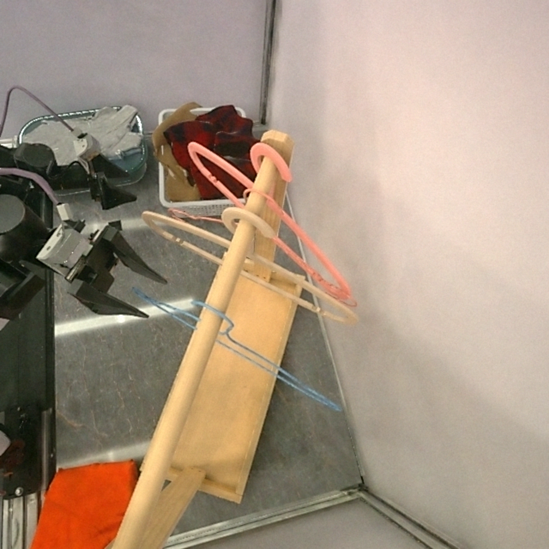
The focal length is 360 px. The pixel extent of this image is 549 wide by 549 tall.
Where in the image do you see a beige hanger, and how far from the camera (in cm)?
(296, 279), 55.5 cm

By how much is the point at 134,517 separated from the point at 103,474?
1.892ft

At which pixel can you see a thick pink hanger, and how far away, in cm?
[237, 173], 61.0 cm

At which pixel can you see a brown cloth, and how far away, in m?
[183, 192], 1.028 m

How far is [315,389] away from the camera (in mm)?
944

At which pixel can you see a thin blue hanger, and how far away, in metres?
(214,310), 0.412 metres

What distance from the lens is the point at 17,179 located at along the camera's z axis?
0.780 m

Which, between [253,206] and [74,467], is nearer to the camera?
[253,206]

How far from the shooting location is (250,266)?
1.008 meters

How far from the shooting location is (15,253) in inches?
18.34

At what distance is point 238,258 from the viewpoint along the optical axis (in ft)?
1.448

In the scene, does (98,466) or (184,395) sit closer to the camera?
(184,395)

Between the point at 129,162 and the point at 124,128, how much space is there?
0.106 m

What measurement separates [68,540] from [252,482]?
40.2 cm

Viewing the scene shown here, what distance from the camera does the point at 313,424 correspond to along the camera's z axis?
914mm

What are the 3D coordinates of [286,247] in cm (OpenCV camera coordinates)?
(2.3, -5.1, 67.5)

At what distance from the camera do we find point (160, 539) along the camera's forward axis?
41.2 cm

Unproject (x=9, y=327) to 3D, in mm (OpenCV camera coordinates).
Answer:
(-690, 138, 933)

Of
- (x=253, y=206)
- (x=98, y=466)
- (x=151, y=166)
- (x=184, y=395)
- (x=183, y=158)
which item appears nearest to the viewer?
(x=184, y=395)

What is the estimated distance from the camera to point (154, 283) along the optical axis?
101.0 centimetres

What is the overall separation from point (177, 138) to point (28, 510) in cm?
98.7
